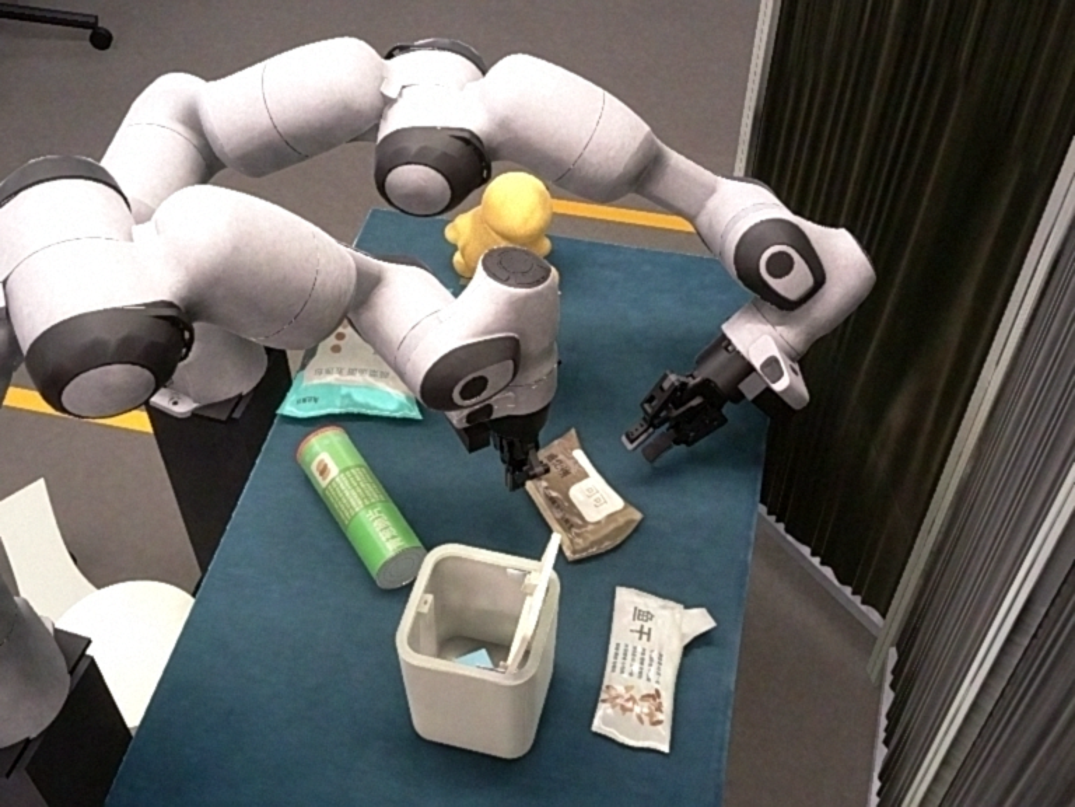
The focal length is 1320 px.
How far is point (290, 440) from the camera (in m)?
1.656
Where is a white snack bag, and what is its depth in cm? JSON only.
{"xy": [655, 635], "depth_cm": 144.9}
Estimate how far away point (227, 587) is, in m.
1.513
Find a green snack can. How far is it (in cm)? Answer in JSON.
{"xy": [336, 467], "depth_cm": 154.6}
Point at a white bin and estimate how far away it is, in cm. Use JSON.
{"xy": [437, 612], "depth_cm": 141.8}
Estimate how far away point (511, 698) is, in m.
1.268
